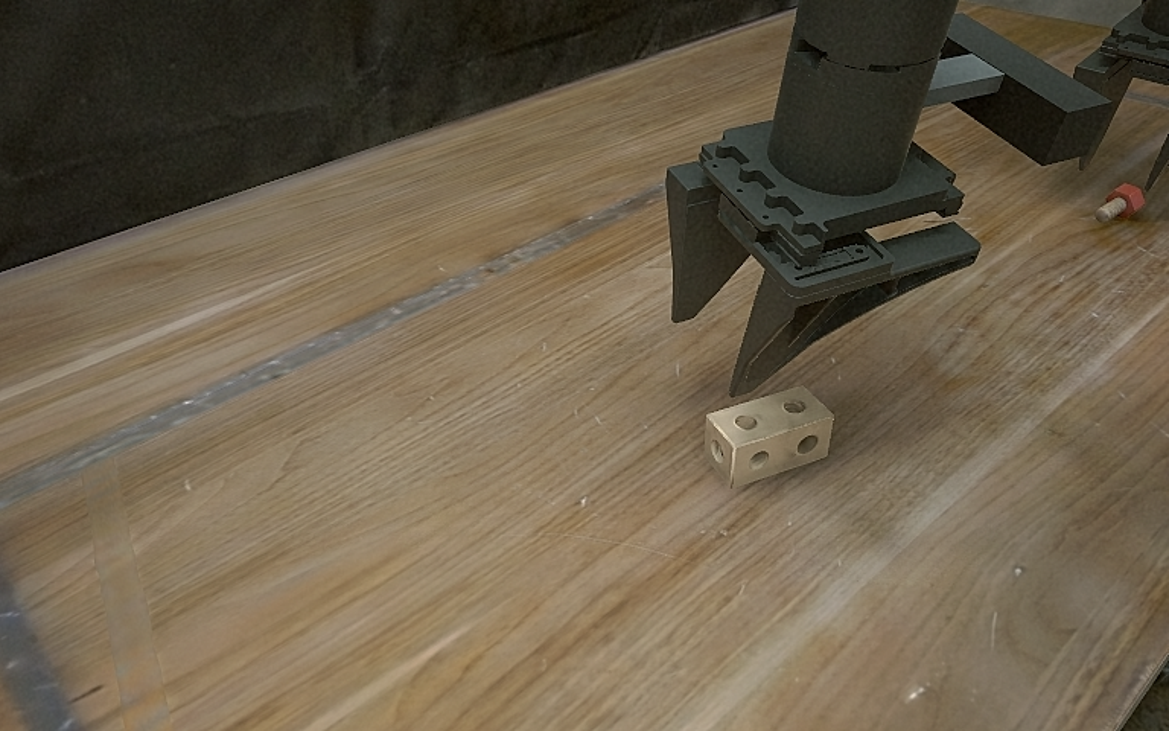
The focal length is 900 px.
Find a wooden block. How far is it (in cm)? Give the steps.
Pixel: (738, 446)
Opposite edges: (705, 456), (832, 414)
Size in the image = √((832 - 705)² + (456 - 414)²) = 134 px
Physical size ≈ 7.1 cm
Distance = focal length × physical size / size in the image = 900 × 7.1 / 134 = 47.7 cm
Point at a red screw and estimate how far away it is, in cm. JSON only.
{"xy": [1118, 200], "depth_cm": 69.4}
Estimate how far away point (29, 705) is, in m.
0.382
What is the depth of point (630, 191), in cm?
77.2
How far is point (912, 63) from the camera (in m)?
0.329
